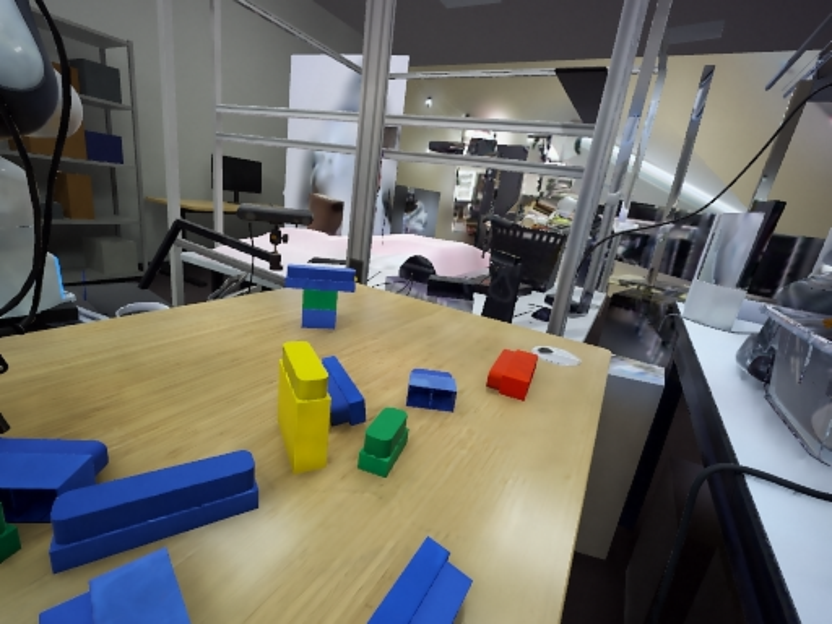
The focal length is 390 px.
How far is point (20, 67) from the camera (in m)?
0.260
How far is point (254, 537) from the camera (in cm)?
29.5
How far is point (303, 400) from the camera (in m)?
0.346
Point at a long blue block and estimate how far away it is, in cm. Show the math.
Position in the image: (124, 519)
Edges: (139, 474), (160, 539)
Span in the image = √((160 - 139)² + (539 - 474)²) = 68 px
True span ≈ 4.9 cm
Depth = focal length · true span / span in the image = 390 · 4.9 / 68 = 28.1 cm
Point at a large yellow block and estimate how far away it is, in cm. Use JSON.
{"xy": [301, 376], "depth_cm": 34.7}
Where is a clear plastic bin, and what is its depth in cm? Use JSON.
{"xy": [805, 405], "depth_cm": 46.6}
